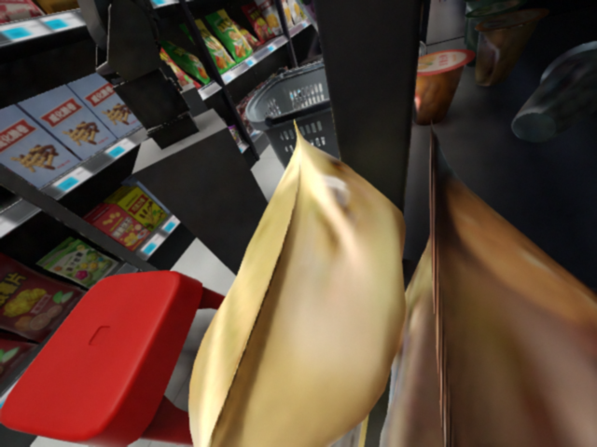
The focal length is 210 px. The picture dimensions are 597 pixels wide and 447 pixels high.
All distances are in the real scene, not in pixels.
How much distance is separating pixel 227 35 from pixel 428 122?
1160 mm

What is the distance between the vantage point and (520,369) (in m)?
0.030

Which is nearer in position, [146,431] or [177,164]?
[177,164]

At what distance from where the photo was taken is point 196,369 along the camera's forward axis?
6.8cm

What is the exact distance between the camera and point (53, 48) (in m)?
0.747

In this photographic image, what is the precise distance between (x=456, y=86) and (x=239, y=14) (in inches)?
72.88

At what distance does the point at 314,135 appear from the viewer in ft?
1.994

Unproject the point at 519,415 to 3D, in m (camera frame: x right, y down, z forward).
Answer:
(0.027, 0.024, 0.026)

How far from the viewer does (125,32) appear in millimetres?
229

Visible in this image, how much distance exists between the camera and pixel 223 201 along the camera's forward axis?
355 mm

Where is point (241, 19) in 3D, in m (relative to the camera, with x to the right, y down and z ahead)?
(-0.410, -1.463, 1.507)

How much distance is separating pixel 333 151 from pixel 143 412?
2.258 feet

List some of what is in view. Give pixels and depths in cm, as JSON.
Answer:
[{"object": "jelly cup", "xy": [578, 89], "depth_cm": 23.2}, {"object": "red chip bag", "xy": [263, 33], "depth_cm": 134.6}, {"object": "gold snack bag", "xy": [273, 354], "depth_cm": 4.4}, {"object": "red plastic stool", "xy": [118, 335], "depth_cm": 36.5}, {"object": "green chip bag", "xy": [239, 47], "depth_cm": 107.4}]

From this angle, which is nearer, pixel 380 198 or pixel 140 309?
pixel 380 198

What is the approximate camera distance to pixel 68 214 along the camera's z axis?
0.570 m

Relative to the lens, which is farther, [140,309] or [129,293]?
[129,293]

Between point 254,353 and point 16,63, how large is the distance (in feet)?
4.082

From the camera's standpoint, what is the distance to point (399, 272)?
5.5 cm
